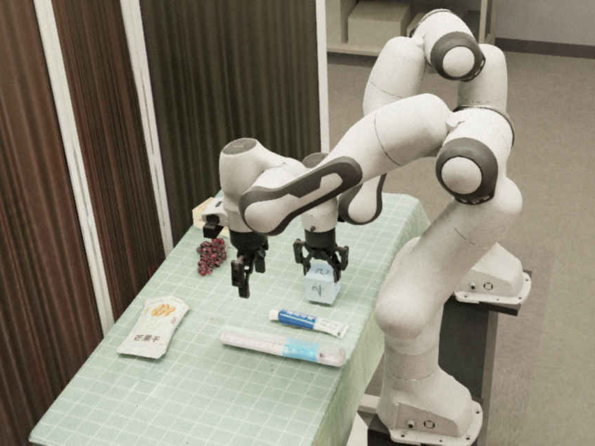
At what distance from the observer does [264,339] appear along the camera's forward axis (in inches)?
82.28

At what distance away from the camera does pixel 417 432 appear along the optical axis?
6.055 feet

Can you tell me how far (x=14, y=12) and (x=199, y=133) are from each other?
1.03 meters

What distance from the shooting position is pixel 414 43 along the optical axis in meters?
1.92

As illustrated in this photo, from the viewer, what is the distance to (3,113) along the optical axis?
6.655 feet

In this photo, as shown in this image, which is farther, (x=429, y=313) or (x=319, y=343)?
(x=319, y=343)

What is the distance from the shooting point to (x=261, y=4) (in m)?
2.79

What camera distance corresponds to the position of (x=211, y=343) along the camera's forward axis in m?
2.15

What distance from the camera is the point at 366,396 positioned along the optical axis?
117.81 inches

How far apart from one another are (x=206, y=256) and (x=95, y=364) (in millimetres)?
466

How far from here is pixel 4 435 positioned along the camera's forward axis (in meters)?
2.31

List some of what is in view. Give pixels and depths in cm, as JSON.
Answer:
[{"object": "blue numbered cube", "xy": [321, 274], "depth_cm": 222.5}, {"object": "white snack bag", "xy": [148, 331], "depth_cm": 216.3}]

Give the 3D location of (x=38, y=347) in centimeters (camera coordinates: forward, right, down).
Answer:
(232.5, -66.7, 32.0)

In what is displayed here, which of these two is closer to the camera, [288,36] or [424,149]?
[424,149]

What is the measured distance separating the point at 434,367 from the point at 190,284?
0.80m

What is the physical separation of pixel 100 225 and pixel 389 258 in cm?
79.0

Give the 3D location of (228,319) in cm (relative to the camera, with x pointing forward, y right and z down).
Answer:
(222.5, -17.1, 23.9)

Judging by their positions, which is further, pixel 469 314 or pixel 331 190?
pixel 469 314
